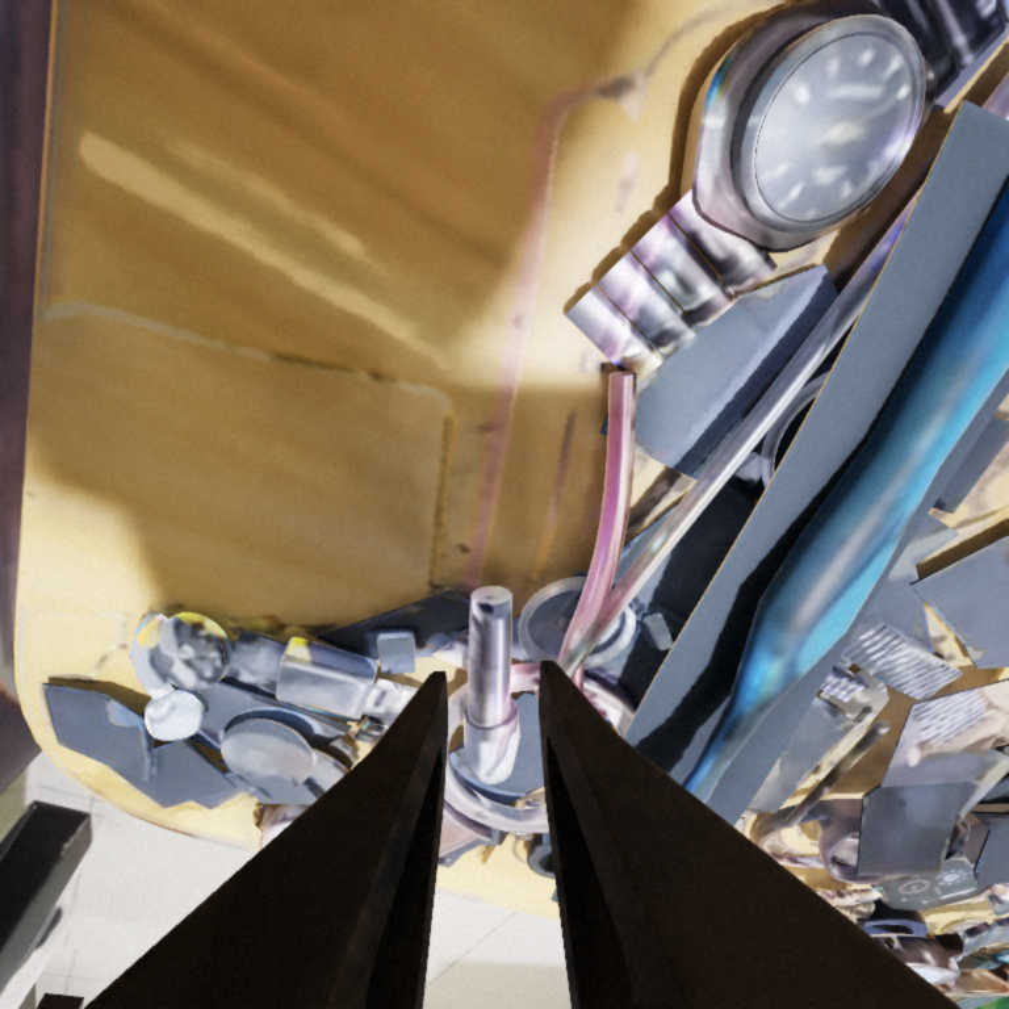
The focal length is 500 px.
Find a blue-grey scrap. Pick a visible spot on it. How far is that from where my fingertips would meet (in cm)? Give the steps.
Where the fingertips would meet: pixel (493, 689), depth ≈ 10.8 cm
Blue-grey scrap: pixel (86, 725), depth ≈ 14.1 cm
Forward = object depth - fingertip depth = 14.1 - 10.8 = 3.3 cm
Right of the fingertips ≈ -11.7 cm
Down from the fingertips ≈ 2.3 cm
Straight-line distance = sqrt(forward^2 + right^2 + down^2) = sqrt(3.3^2 + (-11.7)^2 + 2.3^2) = 12.4 cm
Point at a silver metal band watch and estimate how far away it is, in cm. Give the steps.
Location: (854, 97)
Opposite edges: (733, 45), (899, 168)
Apparent size = sqrt((899 - 733)^2 + (168 - 45)^2) = 207 px
True size ≈ 3.0 cm
Depth = focal length * true size / apparent size = 500 * 3.0 / 207 = 7.2 cm
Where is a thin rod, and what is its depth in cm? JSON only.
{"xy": [750, 427], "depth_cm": 9.4}
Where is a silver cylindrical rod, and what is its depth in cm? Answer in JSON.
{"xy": [493, 756], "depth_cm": 12.7}
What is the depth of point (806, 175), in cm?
7.3
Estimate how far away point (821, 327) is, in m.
0.088
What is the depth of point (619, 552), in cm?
10.8
